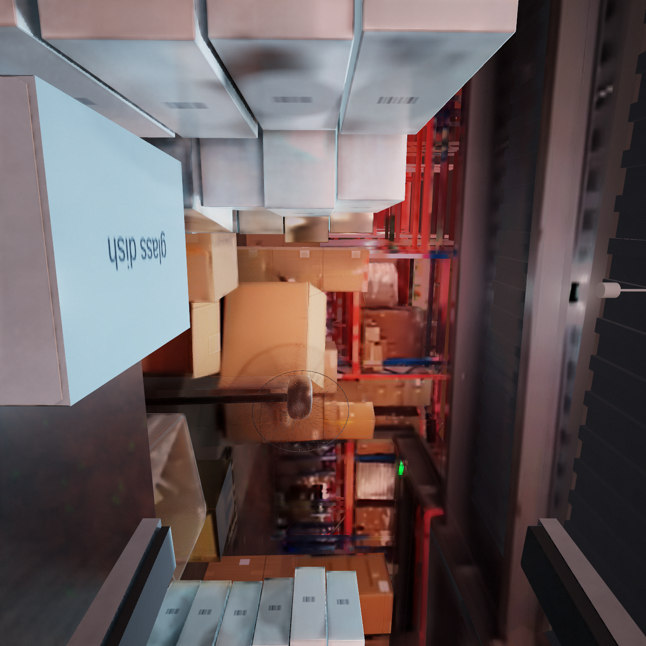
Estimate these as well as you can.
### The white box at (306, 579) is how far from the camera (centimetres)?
87.0 centimetres or so.

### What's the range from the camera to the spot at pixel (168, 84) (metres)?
0.229 metres, roughly.

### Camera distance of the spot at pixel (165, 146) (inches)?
15.4 inches from the camera.

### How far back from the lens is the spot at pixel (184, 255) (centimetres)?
About 36.4 centimetres from the camera.

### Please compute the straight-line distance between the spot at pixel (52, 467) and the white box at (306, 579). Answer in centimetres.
~53.8 centimetres

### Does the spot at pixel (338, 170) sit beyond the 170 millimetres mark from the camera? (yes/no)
yes

